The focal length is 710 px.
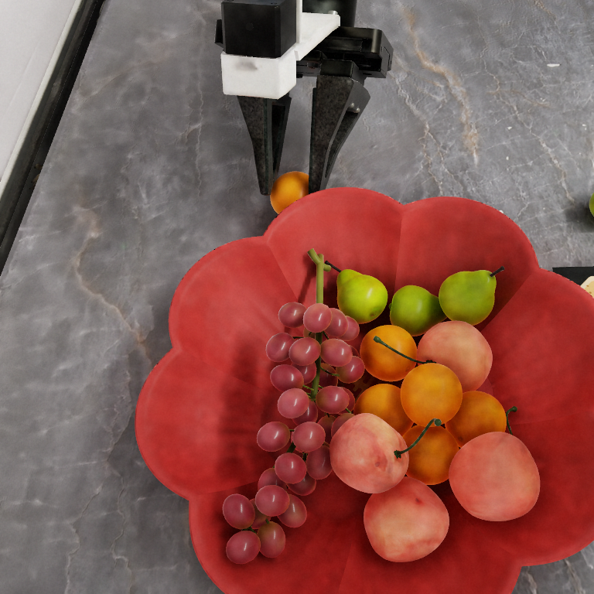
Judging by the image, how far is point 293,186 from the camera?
1.501ft

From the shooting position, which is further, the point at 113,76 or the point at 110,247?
the point at 113,76

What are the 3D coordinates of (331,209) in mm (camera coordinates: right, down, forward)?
(21, -55, 443)

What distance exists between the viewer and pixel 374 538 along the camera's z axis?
0.355 metres

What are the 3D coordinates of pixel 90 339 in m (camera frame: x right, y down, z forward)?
(-0.136, 0.028, 0.468)

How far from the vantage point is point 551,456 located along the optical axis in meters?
0.372

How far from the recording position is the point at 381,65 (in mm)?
428

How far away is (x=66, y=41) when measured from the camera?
645 mm

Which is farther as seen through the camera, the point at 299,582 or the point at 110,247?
the point at 110,247

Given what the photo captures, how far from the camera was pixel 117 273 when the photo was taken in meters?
0.492

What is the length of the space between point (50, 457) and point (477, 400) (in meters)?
0.254

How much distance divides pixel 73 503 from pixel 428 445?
208mm

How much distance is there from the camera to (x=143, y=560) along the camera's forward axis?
15.53 inches

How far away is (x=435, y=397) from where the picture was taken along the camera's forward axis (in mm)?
365

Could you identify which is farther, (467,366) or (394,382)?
(394,382)

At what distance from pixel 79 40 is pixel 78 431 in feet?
1.252

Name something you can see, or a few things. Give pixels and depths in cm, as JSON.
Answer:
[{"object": "green pear", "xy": [455, 299], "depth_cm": 40.2}, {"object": "pink orange fake peach", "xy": [475, 353], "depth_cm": 38.7}]

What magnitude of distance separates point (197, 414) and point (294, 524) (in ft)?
0.279
